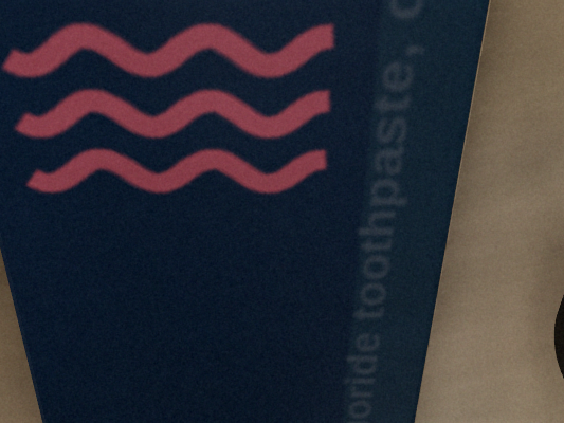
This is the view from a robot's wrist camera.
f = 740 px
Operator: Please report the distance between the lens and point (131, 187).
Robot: 8.1 centimeters
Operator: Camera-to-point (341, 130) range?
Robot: 7.7 centimeters
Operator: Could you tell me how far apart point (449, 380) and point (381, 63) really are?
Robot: 8.3 centimeters
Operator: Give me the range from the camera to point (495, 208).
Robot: 11.8 centimeters
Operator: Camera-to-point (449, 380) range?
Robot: 13.9 centimeters
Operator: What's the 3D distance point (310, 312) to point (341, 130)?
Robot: 2.5 centimeters
